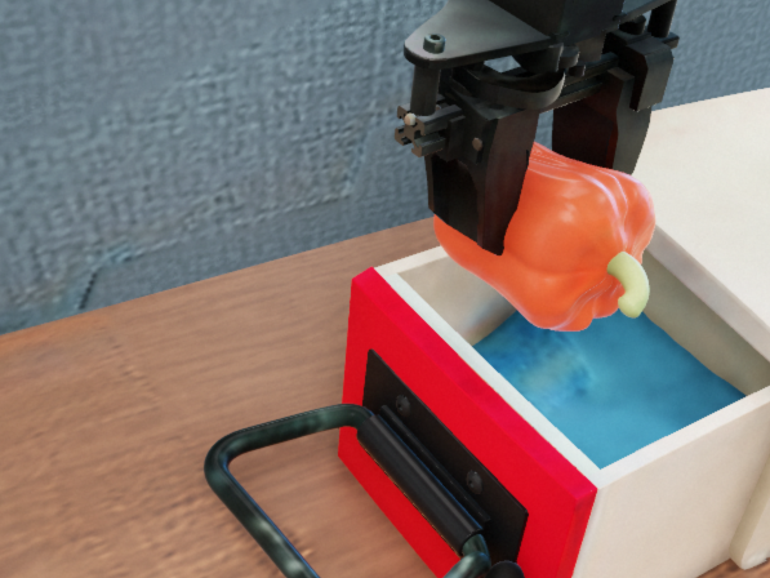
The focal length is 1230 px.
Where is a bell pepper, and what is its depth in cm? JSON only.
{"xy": [568, 238], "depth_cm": 33.4}
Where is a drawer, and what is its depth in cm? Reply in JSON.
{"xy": [597, 533], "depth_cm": 36.8}
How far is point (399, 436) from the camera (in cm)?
40.6
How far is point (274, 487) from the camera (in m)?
0.45
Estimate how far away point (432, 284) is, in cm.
42.2
